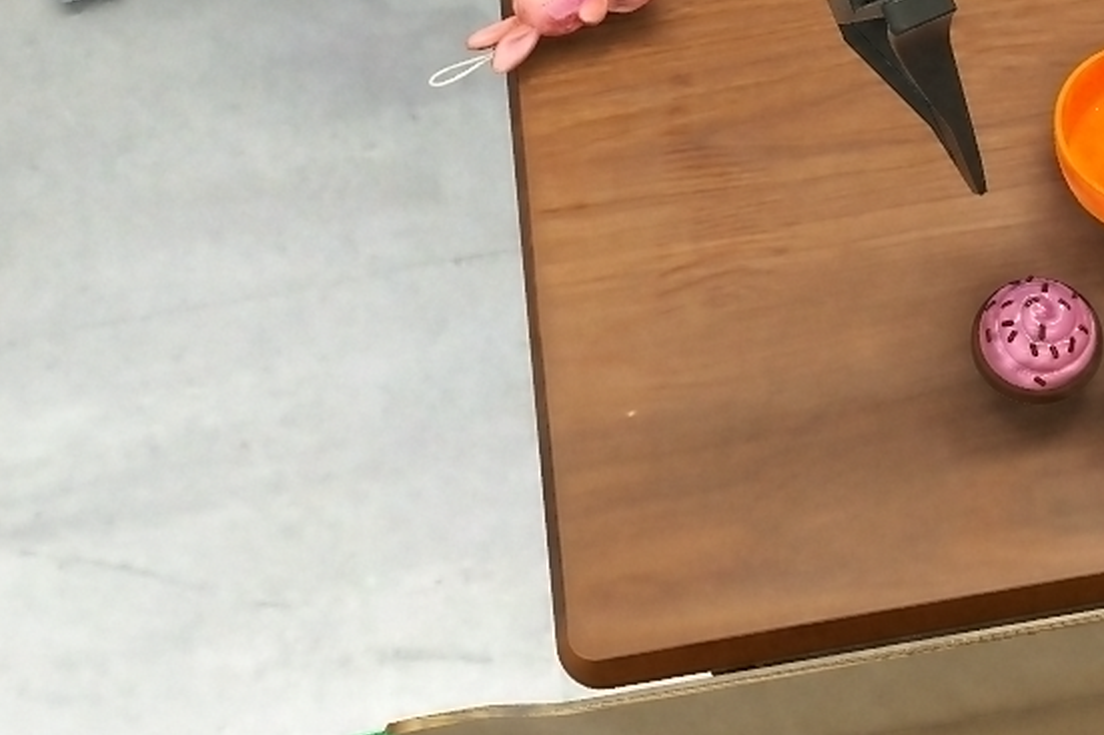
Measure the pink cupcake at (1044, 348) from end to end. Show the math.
Real size ≈ 5.0 cm
Opposite edges: (990, 294), (1083, 388)
Apparent size = √((1083 − 990)² + (388 − 294)²) = 132 px
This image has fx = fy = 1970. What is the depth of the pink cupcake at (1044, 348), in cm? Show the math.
Distance from the camera = focal length × real size / apparent size = 1970 × 5.0 / 132 = 74.6 cm
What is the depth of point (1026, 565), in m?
0.74
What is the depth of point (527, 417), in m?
1.61
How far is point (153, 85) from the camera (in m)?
1.80
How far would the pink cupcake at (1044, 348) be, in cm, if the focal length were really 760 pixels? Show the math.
Distance from the camera = focal length × real size / apparent size = 760 × 5.0 / 132 = 28.8 cm
